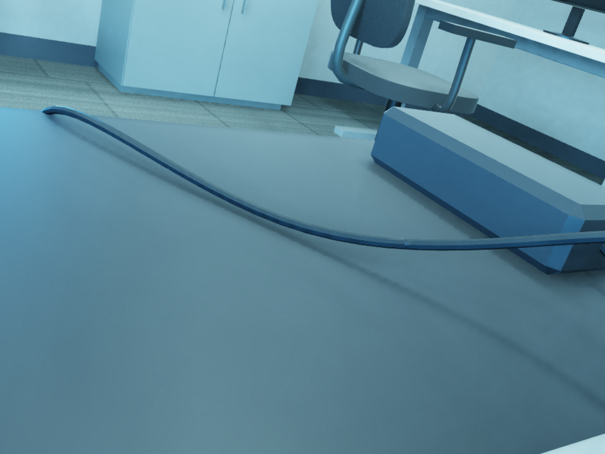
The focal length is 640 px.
In this photo, of the spot at pixel [438, 416] and the spot at pixel [51, 130], the more distant one is the spot at pixel [51, 130].
Of the spot at pixel [120, 357] and the spot at pixel [384, 349], the camera is closer to the spot at pixel [120, 357].
The camera is separated from the spot at pixel [270, 311] by 195 millimetres.
Of the spot at pixel [103, 290] and the spot at pixel [542, 365], the more distant from the viewpoint is the spot at pixel [542, 365].
